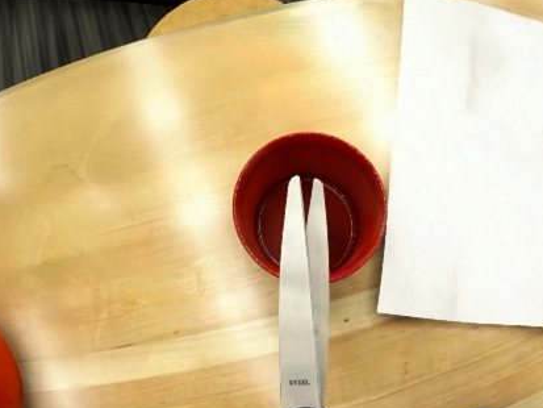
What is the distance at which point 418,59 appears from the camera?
0.323m

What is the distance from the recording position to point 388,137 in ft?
1.027

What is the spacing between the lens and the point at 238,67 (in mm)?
331

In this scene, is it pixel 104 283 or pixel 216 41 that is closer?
pixel 104 283

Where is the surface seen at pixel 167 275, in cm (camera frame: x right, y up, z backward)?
(-7.8, -5.4, -30.2)

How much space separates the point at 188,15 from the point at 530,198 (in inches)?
26.10

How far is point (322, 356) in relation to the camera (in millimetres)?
134

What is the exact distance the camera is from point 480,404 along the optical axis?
0.882 feet

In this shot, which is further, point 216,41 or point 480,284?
point 216,41

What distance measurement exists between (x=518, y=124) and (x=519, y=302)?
151 mm

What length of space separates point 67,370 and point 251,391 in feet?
0.495

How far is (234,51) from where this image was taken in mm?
334

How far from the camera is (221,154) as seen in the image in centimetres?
31.8

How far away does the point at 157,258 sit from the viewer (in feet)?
1.001

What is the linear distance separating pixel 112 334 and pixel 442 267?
255 millimetres

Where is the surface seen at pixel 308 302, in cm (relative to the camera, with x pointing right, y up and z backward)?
(1.2, -3.4, -14.1)

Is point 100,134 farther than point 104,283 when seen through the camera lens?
Yes
